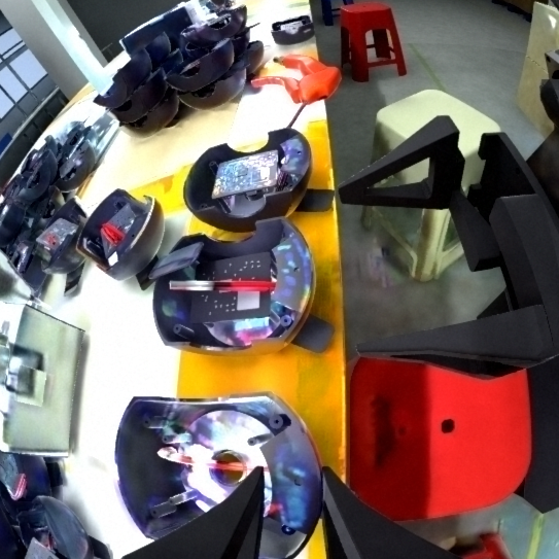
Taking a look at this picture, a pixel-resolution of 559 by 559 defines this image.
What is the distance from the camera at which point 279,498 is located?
0.288ft

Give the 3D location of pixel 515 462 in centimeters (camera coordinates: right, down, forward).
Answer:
(31.0, 24.8, 23.4)

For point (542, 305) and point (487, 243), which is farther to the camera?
point (487, 243)

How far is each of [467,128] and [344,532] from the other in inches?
29.13

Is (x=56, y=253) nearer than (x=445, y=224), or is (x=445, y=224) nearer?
(x=56, y=253)

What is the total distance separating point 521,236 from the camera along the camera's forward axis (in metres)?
0.084

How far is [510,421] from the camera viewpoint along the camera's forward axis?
262 millimetres

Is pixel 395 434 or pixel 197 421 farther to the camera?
pixel 395 434

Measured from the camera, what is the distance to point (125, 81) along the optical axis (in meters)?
0.269

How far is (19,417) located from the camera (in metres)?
0.141

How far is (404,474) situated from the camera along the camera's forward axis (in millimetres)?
284

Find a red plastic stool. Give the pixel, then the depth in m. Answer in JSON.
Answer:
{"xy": [485, 536], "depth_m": 0.418}

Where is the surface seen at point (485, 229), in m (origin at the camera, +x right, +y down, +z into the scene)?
(0.120, -0.029, 0.136)

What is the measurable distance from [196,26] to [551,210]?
49.9cm

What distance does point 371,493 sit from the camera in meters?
0.285

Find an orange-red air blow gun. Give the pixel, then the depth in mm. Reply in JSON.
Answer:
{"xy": [313, 83], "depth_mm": 264}

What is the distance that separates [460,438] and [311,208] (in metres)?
0.340

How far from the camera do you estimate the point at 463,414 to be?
0.958ft

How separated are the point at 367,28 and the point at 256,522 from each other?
186.2 cm
